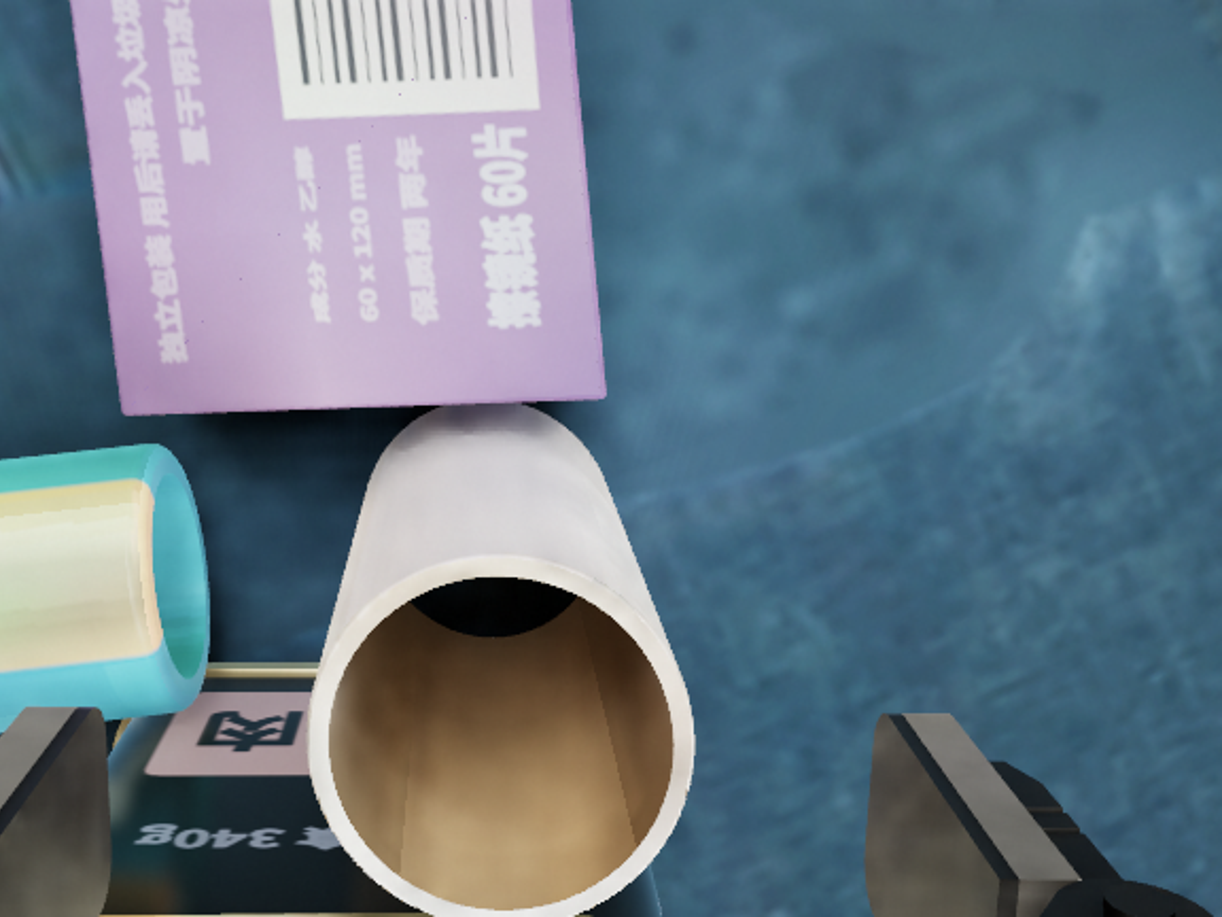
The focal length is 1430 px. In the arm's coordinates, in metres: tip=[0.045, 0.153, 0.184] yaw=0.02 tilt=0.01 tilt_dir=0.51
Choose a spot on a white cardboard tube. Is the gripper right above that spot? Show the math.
White cardboard tube: pixel (575, 814)
Going straight down, the gripper lands at: (490, 519)
Error right in the image ≈ 0.012 m
Error up in the image ≈ -0.020 m
Image right, in the arm's axes = (cos(yaw), sin(yaw)) = (cos(0.02), sin(0.02)) = (1.000, 0.020)
Image up, in the arm's axes = (-sin(yaw), cos(yaw)) = (-0.020, 1.000)
Move = error right · image right + error up · image up = 0.012 · (1.000, 0.020) + (-0.020) · (-0.020, 1.000) = (0.012, -0.020) m
New position = tip + move = (0.045, 0.153) + (0.012, -0.020) = (0.057, 0.133) m
Length of the move = √(0.012² + (-0.020)²) = 0.023 m
Lined up (within 0.02 m)? 0.023 ≥ 0.02, so no
